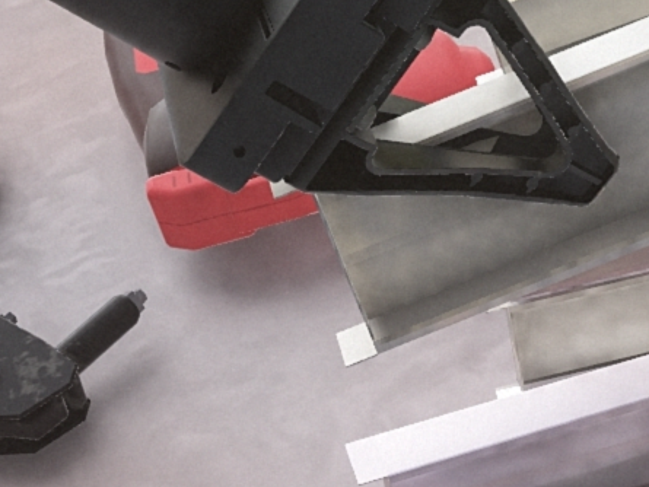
- I want to know how far the spot at (572, 145) is from the spot at (463, 301). (Unit: m) Digits only.
= 0.049
- Compute the norm of the vector from the spot at (428, 257) to the spot at (360, 31). (Unit: m) Digits only.
= 0.104
- What's the z-distance of the spot at (428, 257) from the camera? (Unit: m) Digits only.
= 0.430
- How far off is the spot at (360, 31) from whoever took this picture? (Unit: m) Digits only.
= 0.338
- Estimate depth: the spot at (572, 145). (Unit: m) Digits only.
= 0.405
- How far from the camera would you say the spot at (118, 43) is? (Unit: m) Digits only.
= 0.844
